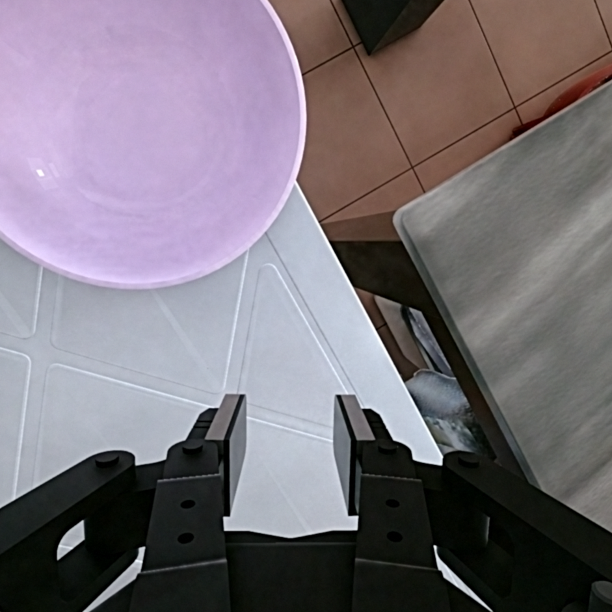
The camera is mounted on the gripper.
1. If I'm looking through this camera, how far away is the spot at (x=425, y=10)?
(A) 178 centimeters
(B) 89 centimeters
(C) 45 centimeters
(B)
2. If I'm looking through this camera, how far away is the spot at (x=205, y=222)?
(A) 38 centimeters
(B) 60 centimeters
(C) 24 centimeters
(C)
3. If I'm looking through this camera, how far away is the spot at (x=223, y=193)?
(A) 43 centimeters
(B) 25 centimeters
(B)
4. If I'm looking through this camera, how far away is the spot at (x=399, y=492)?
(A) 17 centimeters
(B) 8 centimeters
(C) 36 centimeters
(B)
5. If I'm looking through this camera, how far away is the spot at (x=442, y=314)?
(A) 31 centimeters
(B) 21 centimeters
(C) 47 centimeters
(A)
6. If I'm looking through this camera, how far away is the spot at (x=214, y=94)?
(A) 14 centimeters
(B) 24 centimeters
(B)
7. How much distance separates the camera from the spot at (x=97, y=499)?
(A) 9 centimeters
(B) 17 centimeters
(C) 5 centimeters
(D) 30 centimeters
(A)
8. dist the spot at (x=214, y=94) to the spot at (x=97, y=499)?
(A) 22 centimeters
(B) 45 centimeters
(A)
